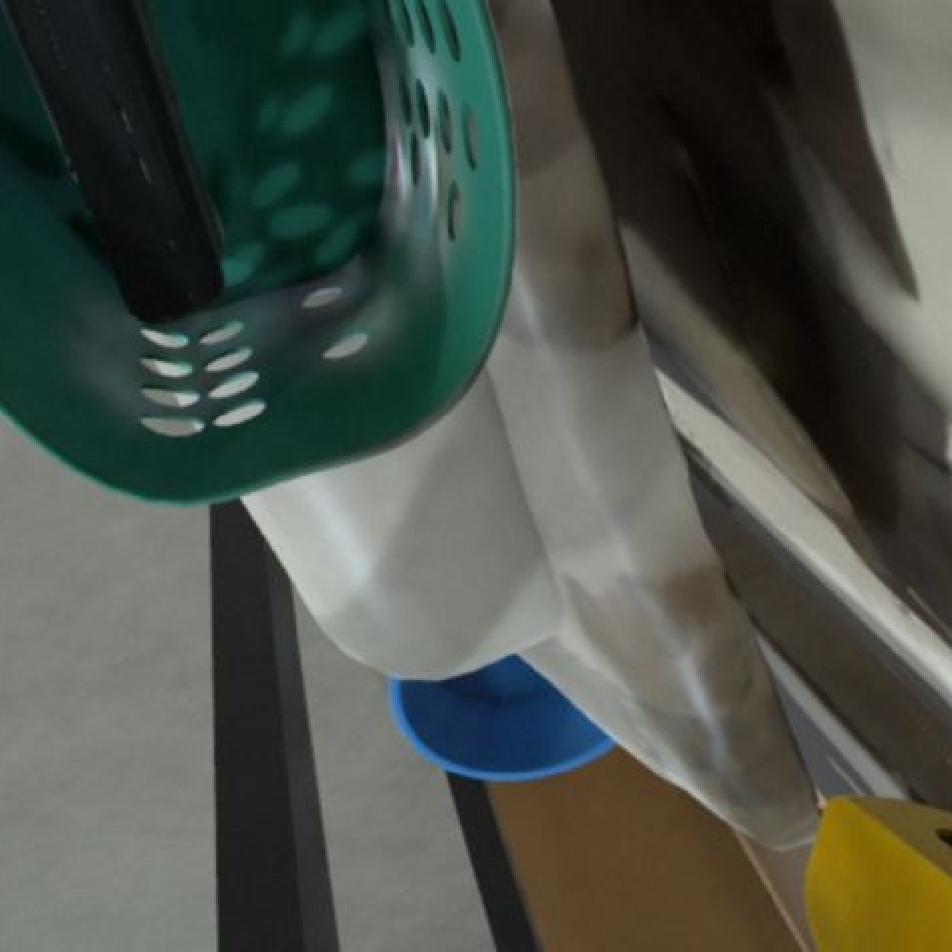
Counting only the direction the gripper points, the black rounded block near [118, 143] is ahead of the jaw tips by 0.20 m.
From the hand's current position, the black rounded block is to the left.
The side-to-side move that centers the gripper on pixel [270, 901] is 0.03 m left.
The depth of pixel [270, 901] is 0.47 m.
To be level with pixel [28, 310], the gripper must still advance 0.20 m.
